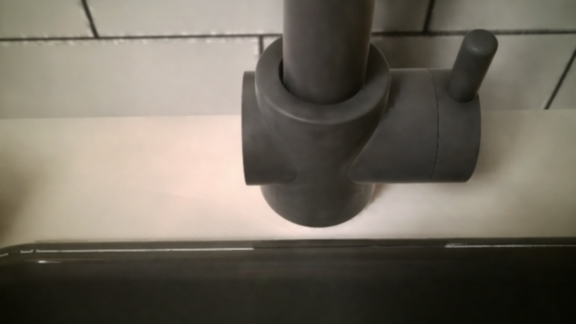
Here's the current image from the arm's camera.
depth of the faucet located at (355, 144)
Roughly 14.7 cm

What's the depth of the point at (574, 196) in this frame?
Roughly 18.1 cm

How far is the point at (195, 318) from where the picture was taken?
Roughly 17.9 cm

How far is the point at (103, 287) from where the picture was taken?
Roughly 17.0 cm

Find the distance between the point at (499, 250) and the camera.
Roughly 16.4 cm

How big is the depth gap between the point at (91, 151) and the point at (476, 278)?
Roughly 2.8 cm

